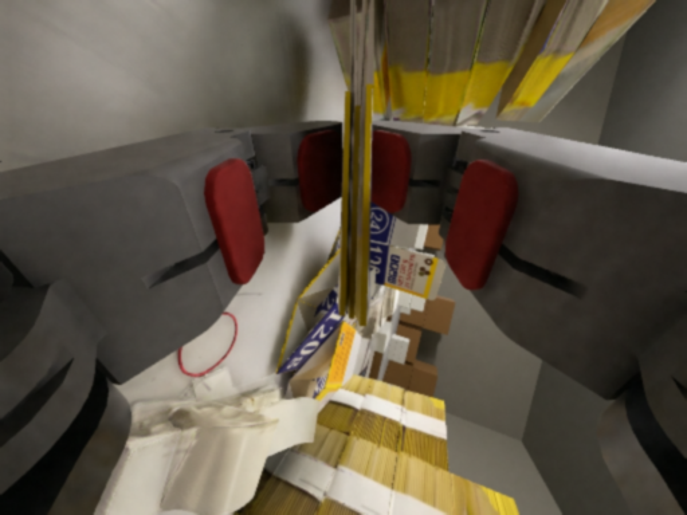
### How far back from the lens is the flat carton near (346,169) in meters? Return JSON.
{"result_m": 0.075}

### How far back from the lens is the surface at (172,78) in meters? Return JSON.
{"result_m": 0.120}

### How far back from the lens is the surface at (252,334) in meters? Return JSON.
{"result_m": 0.230}

